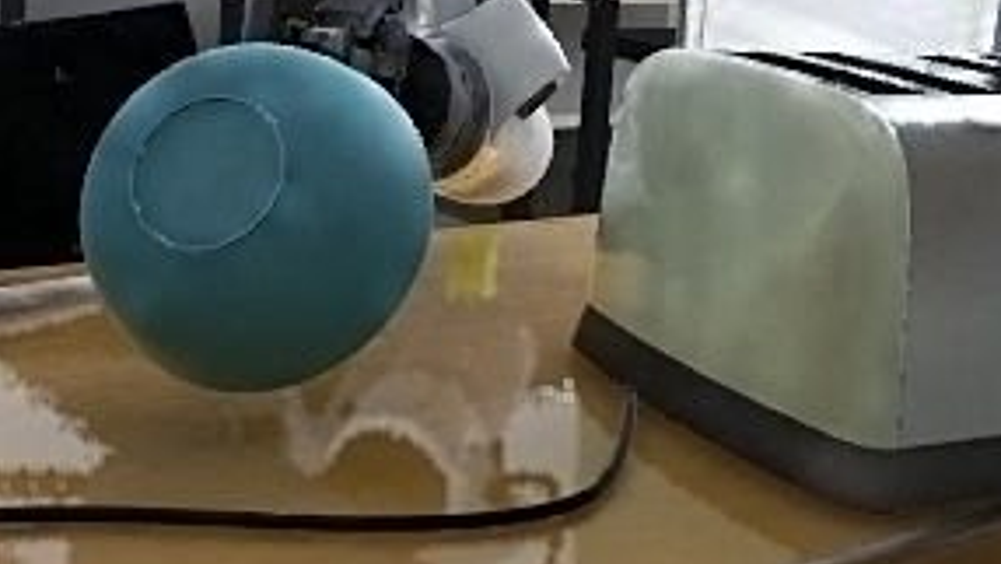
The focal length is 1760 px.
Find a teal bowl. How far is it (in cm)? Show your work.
Position in the image: (295, 183)
Endpoints: (129, 341), (382, 88)
Apparent span = √((382 − 129)² + (341 − 88)²) = 358 px
Physical span ≈ 16.3 cm
Distance from the camera = focal length × physical span ÷ apparent span = 1760 × 16.3 ÷ 358 = 80.1 cm
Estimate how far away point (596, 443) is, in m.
0.83
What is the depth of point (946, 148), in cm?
77.8
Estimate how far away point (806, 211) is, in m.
0.80
